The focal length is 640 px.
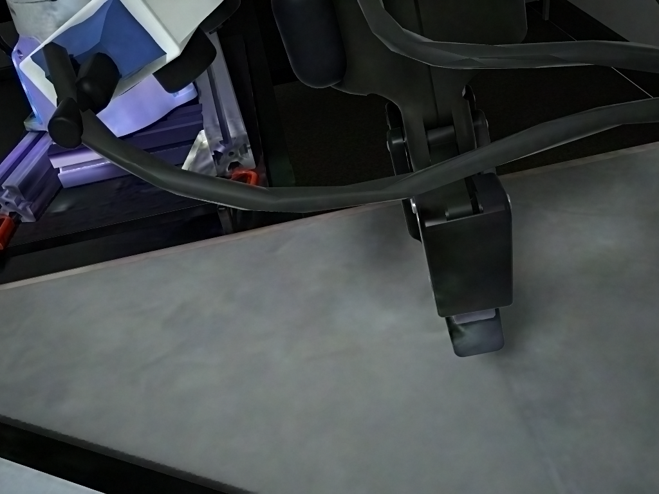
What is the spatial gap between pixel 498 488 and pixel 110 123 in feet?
1.641

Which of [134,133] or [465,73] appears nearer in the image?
[465,73]

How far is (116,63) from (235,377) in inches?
12.29

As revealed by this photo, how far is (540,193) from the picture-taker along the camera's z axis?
537 millimetres

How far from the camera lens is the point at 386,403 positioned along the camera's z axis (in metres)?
0.397

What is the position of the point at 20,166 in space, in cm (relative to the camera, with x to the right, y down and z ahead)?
(-31.1, -8.1, 64.7)

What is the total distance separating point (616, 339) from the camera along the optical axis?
16.09 inches

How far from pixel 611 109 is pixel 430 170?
0.038 m

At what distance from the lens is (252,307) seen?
1.582 feet

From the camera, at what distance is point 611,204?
1.683 ft

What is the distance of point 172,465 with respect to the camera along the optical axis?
38.6 cm

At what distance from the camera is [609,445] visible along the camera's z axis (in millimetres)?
354

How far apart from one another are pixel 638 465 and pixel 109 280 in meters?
0.406

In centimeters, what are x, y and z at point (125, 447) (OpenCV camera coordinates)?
(-12.7, 12.5, 40.1)

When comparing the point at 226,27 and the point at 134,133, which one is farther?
the point at 226,27

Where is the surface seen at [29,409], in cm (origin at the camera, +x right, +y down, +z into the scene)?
(-20.4, 11.1, 43.7)

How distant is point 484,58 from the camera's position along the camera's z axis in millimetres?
122

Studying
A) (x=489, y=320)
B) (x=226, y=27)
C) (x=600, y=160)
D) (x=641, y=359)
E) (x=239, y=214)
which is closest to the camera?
(x=489, y=320)

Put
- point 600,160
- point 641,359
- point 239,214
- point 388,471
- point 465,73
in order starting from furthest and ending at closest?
point 239,214, point 600,160, point 641,359, point 388,471, point 465,73

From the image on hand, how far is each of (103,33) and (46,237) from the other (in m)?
0.528

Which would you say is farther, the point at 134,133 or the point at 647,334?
the point at 134,133

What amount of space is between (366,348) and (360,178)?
156.6 centimetres

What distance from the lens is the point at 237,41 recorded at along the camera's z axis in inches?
37.61
